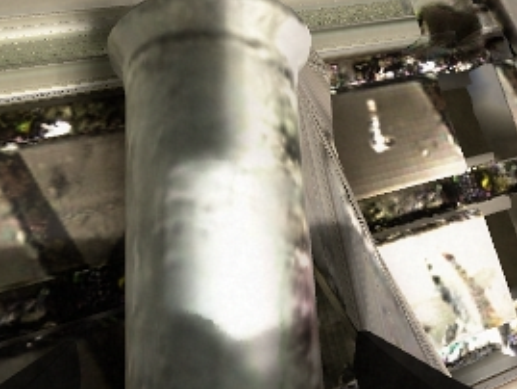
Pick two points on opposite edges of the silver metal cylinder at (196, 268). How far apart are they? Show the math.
Physical size ≈ 4.5 cm
Edges: (125, 271), (313, 265)
Size in the image = √((313 − 125)² + (271 − 265)²) = 188 px
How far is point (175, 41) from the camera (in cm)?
9.2
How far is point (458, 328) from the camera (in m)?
0.148
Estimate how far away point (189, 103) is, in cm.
8.9
